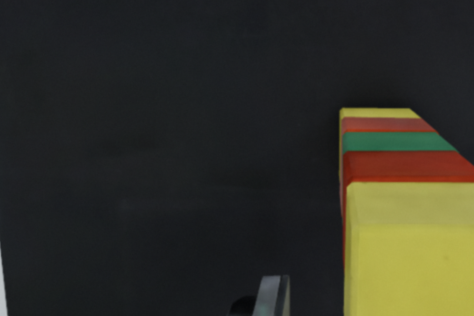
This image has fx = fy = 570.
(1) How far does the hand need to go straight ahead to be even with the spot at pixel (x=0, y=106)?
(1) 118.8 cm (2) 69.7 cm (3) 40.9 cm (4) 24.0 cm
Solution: 4
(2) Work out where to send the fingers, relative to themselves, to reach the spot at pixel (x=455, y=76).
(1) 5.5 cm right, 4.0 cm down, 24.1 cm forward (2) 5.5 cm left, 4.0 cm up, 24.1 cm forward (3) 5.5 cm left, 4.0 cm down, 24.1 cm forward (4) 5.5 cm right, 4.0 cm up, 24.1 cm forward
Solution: 4
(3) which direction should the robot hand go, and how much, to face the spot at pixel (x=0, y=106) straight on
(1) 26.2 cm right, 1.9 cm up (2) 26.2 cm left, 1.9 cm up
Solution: 2
